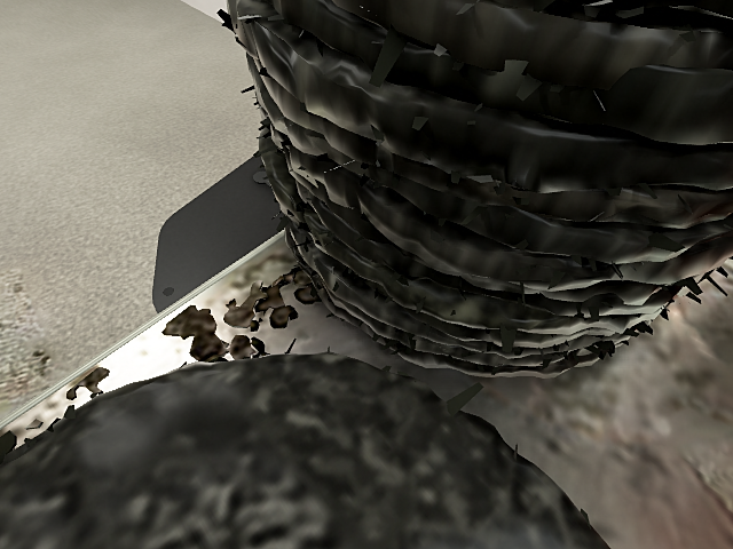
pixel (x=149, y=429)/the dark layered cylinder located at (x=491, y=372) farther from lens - The dark layered cylinder located at (x=491, y=372)
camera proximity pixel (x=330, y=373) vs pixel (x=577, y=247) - Pixel (x=577, y=247)
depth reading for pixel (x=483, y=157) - 8.4 centimetres
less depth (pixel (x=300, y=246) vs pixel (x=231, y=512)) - Pixel (x=231, y=512)
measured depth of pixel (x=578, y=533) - 10.7 centimetres
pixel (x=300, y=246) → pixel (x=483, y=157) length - 10.0 centimetres
